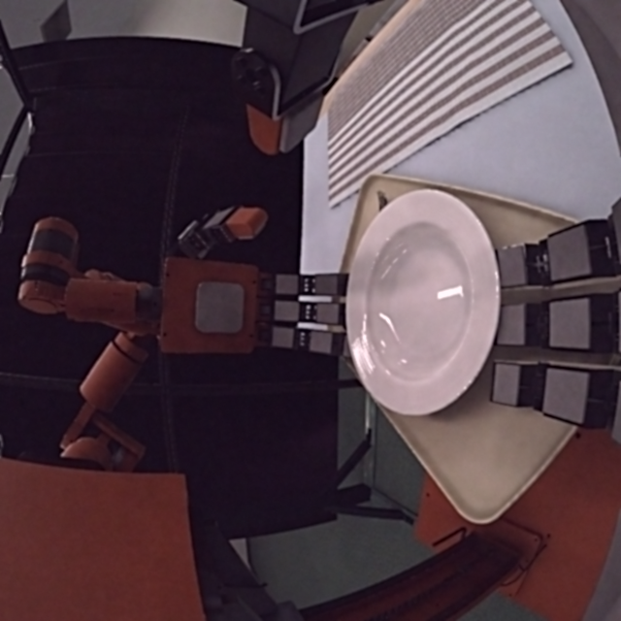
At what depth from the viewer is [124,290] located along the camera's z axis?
30.9 cm

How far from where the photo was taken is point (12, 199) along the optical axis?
1.016 metres

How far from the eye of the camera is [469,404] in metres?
0.244

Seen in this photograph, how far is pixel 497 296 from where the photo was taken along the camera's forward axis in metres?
0.180

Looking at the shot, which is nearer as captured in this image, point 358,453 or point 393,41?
point 393,41

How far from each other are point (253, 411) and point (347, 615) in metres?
1.319

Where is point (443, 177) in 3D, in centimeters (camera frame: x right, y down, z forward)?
(14.4, -14.4, 28.4)

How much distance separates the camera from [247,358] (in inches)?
62.18

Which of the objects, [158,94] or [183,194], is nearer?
[158,94]

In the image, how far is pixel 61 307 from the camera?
282 millimetres

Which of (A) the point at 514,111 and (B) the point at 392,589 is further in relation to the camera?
(B) the point at 392,589

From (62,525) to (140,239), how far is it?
1.431 metres

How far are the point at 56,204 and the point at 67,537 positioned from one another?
167.6cm

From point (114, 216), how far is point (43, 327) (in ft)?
2.261

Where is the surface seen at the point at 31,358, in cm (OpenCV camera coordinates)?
(-143.7, 24.7, 108.5)

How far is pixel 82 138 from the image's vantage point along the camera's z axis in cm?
122.8

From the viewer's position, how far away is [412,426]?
0.310m
